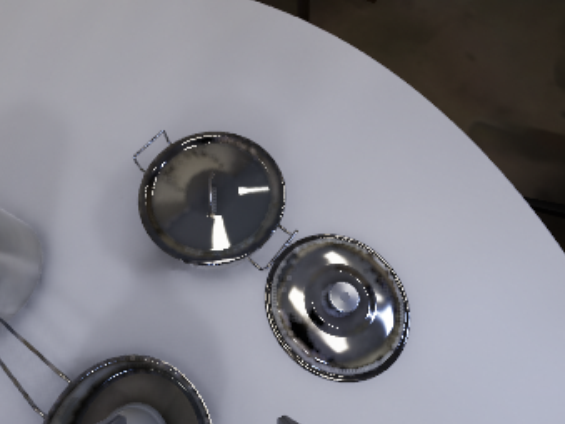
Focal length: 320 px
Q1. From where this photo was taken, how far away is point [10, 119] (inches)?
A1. 10.0 inches

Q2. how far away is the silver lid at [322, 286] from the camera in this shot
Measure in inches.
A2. 8.9 inches

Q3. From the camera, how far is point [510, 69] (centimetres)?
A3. 140.2 centimetres

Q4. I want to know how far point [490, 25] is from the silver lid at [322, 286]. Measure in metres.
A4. 1.712 metres

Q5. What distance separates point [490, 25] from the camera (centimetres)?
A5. 149.3 centimetres

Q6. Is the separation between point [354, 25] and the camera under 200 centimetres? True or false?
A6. true

